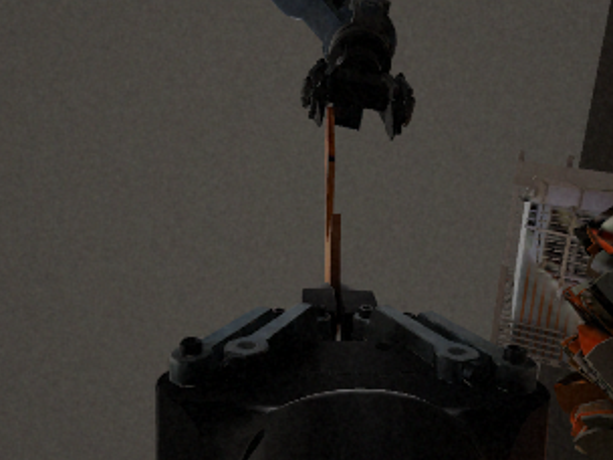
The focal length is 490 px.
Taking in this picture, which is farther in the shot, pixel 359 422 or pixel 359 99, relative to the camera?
pixel 359 99

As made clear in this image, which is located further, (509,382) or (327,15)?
(327,15)

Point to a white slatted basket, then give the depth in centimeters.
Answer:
(565,184), 72.7 centimeters

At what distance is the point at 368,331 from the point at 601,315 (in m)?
0.448

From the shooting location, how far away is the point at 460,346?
12.5 cm

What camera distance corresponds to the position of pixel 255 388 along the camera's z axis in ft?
0.380

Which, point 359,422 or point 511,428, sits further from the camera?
point 511,428

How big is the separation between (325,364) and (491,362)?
0.041 meters

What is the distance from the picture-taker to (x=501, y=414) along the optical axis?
4.23 inches

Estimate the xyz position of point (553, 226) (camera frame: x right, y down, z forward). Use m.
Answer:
(0.393, -0.007, 0.762)

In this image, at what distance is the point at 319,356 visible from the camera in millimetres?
133

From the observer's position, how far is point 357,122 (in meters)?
0.595

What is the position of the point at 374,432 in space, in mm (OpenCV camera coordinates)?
(11, 31, 78)

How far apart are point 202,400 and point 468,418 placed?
0.057 meters

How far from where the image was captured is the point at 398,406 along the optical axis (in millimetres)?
86

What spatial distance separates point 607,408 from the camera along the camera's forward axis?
54.9 centimetres

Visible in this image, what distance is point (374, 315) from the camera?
6.06 inches

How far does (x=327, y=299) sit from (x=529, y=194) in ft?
2.198
